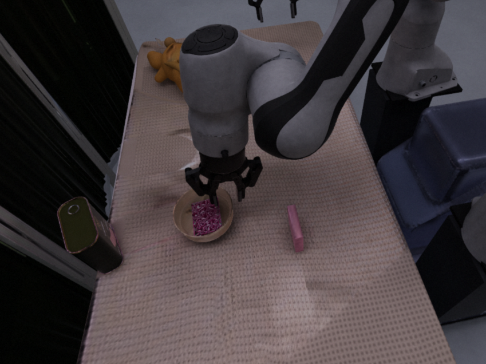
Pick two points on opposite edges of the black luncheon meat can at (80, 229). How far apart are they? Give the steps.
Real size ≈ 15.8 cm
Edges: (59, 207), (118, 268)
Size in the image = √((118 − 59)² + (268 − 207)²) = 85 px
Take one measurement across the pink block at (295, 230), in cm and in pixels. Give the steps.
Real size ≈ 9.2 cm
Edges: (290, 205), (300, 251)
Size in the image = √((300 − 290)² + (251 − 205)²) = 47 px
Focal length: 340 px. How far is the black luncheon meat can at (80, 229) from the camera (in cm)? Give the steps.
Depth = focal length × real size / size in the image = 340 × 15.8 / 85 = 63.2 cm
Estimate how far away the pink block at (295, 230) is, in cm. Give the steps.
Depth = focal length × real size / size in the image = 340 × 9.2 / 47 = 66.6 cm
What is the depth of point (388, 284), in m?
0.621
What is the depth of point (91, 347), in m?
0.577
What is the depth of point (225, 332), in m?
0.582
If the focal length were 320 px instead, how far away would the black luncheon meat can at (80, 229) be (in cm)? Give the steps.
Depth = focal length × real size / size in the image = 320 × 15.8 / 85 = 59.5 cm
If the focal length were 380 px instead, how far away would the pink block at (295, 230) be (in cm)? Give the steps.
Depth = focal length × real size / size in the image = 380 × 9.2 / 47 = 74.4 cm
